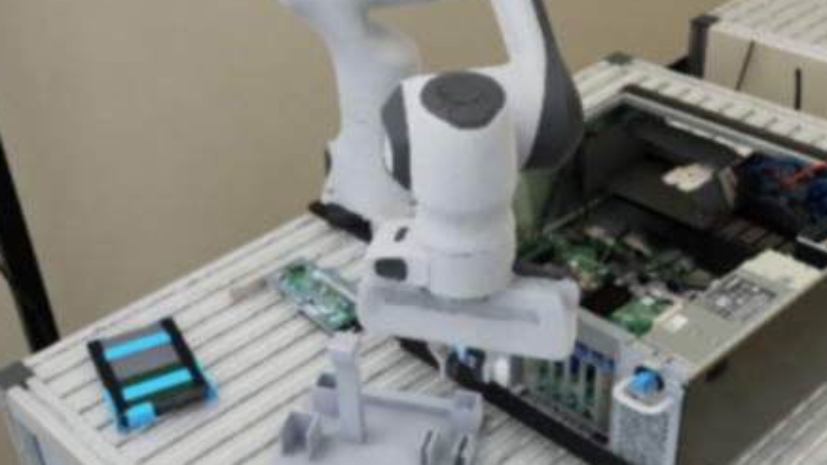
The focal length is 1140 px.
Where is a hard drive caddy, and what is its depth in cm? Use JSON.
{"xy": [139, 378], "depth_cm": 131.0}
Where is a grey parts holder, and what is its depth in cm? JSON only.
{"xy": [349, 422], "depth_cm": 120.2}
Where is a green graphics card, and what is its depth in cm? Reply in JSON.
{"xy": [327, 291], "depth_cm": 143.4}
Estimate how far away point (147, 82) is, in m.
2.266
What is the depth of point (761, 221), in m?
1.385
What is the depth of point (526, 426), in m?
1.232
